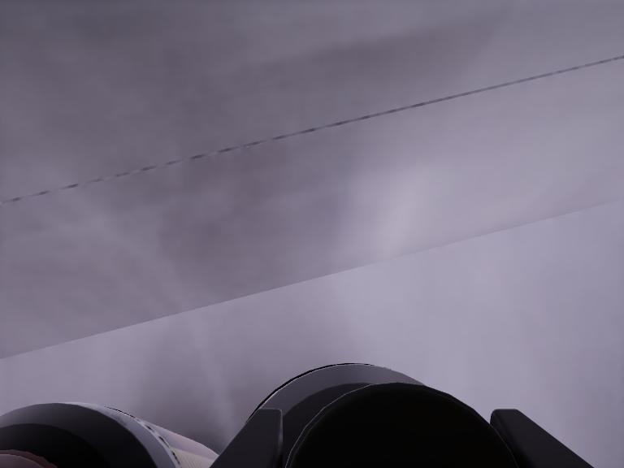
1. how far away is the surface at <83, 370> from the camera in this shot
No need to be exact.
Approximately 0.35 m.
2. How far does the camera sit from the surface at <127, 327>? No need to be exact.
About 0.36 m.
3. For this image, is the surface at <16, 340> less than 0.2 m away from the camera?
no
